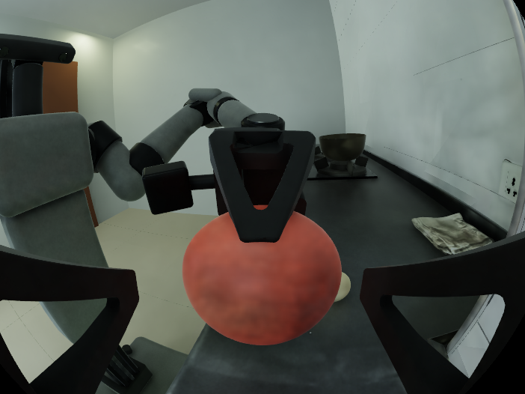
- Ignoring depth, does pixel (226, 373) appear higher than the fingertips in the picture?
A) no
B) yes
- A
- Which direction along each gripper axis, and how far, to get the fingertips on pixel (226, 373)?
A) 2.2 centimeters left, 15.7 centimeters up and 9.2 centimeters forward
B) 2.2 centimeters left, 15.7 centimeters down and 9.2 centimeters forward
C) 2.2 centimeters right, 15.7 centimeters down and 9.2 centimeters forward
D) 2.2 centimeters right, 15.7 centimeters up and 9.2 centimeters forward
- B
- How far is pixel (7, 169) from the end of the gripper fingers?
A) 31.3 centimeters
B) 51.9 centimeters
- A
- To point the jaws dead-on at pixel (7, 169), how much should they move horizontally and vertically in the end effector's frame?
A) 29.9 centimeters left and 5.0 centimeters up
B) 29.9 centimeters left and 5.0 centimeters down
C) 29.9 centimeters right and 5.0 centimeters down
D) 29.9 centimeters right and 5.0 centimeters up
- A
